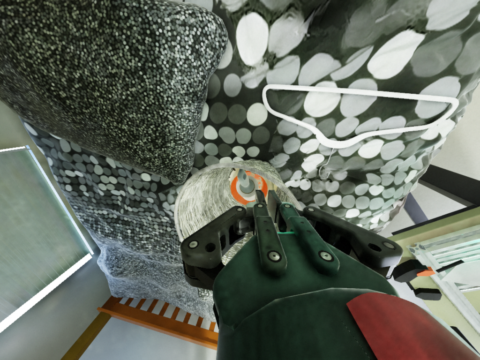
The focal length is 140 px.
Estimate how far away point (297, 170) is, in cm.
47.3
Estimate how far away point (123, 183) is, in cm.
65.3
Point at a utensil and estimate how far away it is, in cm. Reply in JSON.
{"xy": [245, 183], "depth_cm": 30.7}
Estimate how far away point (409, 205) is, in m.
1.014
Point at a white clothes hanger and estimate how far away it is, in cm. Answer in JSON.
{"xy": [422, 97], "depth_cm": 32.3}
